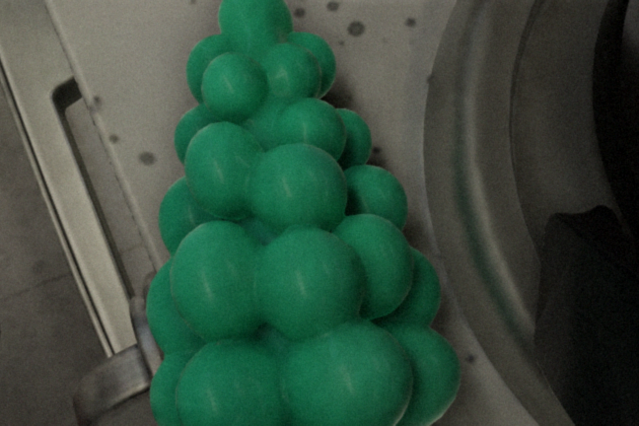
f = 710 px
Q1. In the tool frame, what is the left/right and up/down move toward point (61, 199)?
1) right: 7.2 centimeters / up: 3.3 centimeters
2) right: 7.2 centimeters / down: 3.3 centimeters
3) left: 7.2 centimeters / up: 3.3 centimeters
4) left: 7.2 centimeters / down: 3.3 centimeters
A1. 4

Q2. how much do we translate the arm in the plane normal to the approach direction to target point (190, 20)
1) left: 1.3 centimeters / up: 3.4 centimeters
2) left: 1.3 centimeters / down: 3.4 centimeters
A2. 1

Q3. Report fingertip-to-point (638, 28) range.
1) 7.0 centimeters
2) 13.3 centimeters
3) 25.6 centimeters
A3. 1

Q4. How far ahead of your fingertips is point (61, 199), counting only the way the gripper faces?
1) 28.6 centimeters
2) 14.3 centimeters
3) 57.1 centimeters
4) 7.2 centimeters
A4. 2

